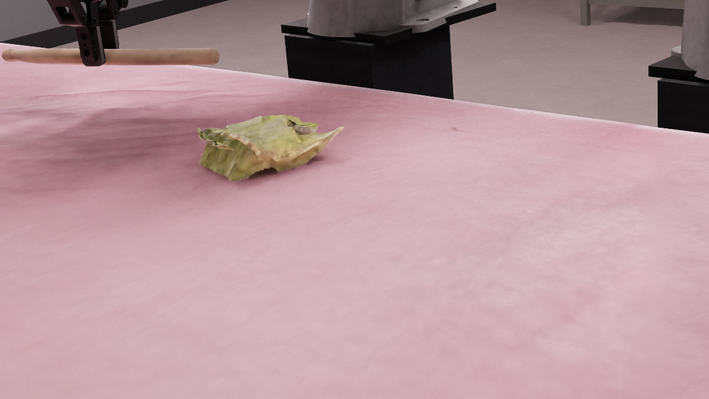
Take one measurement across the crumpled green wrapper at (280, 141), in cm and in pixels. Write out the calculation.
Actual size ≈ 11.7 cm
Edges: (201, 157), (342, 129)
Apparent size = sqrt((342 - 201)^2 + (157 - 129)^2) = 144 px
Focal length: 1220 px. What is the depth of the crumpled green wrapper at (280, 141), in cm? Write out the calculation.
Depth = focal length * actual size / apparent size = 1220 * 11.7 / 144 = 99.1 cm
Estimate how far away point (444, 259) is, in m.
0.754
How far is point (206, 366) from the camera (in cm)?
64.2
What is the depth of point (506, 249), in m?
0.760
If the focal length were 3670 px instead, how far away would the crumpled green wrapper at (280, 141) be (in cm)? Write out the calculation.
Depth = focal length * actual size / apparent size = 3670 * 11.7 / 144 = 298.2 cm
